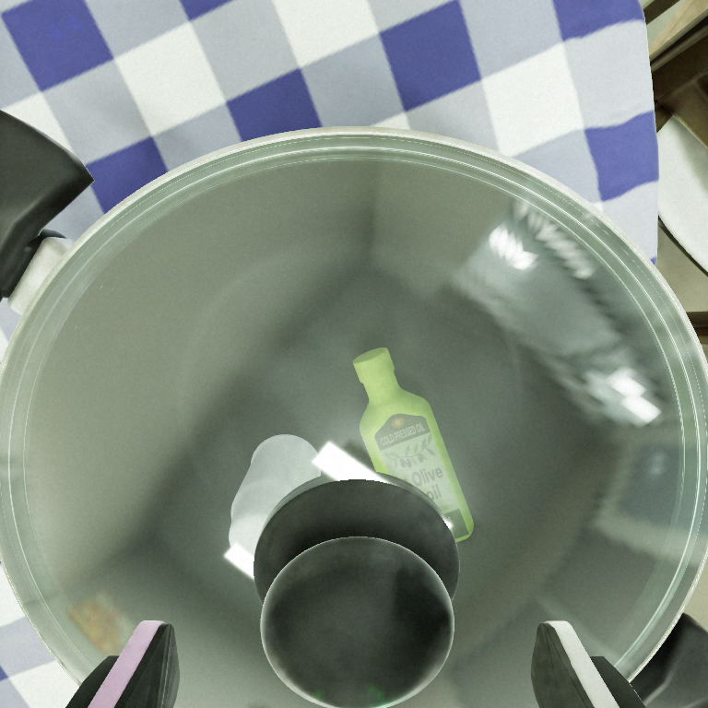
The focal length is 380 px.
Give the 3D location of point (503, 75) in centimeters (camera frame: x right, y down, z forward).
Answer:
(7.9, -14.7, 20.1)

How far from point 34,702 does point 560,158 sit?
511 millimetres

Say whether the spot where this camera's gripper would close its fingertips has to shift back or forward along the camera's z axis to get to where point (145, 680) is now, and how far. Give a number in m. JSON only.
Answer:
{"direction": "back", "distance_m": 0.029}

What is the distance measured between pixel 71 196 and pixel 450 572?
164 millimetres

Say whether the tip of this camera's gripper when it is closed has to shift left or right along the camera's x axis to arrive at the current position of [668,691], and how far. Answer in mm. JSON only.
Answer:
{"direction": "right", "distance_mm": 125}

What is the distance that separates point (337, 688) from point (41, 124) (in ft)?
0.927

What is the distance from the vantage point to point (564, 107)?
0.671 feet

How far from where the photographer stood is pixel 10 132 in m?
0.112

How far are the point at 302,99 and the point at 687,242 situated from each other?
1.989 feet

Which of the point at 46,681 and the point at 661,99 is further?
the point at 661,99

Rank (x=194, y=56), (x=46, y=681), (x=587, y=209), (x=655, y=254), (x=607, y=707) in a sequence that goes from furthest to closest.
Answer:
(x=46, y=681) > (x=655, y=254) > (x=194, y=56) > (x=587, y=209) > (x=607, y=707)

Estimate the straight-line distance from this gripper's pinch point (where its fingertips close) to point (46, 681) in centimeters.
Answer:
33.2

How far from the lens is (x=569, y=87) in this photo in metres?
0.203

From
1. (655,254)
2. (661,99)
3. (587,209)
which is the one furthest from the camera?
(661,99)

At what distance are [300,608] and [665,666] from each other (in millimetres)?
168

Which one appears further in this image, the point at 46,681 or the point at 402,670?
the point at 46,681

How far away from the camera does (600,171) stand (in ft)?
0.692

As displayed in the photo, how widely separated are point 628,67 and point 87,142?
290 millimetres

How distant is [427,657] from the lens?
8.7 cm

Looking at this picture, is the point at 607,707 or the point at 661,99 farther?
the point at 661,99

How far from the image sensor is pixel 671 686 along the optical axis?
0.499 ft

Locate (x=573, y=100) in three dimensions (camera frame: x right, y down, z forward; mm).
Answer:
(117, -135, 204)

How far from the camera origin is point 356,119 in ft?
0.673

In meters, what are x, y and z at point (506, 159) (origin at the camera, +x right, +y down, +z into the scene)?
(0.043, -0.054, 0.107)

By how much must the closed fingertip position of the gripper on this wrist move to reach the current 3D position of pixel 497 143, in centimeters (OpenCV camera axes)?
(7.7, -18.3, 10.2)

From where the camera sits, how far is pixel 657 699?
153 mm

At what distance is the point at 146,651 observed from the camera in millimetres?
81
